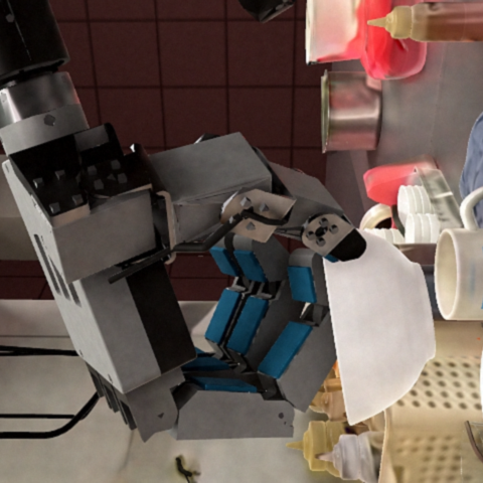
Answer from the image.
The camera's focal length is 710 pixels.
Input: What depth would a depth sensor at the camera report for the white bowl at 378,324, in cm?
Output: roughly 33.2 centimetres
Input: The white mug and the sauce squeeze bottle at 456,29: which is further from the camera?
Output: the sauce squeeze bottle
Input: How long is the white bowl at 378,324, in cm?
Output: roughly 8.5 centimetres
